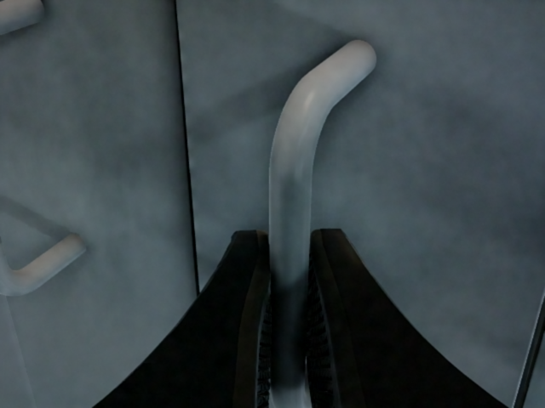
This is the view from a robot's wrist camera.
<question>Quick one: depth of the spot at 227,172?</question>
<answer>13.4 cm.</answer>
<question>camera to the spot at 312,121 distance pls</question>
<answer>9.0 cm.</answer>
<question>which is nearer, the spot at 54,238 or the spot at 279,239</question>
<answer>The spot at 279,239.</answer>
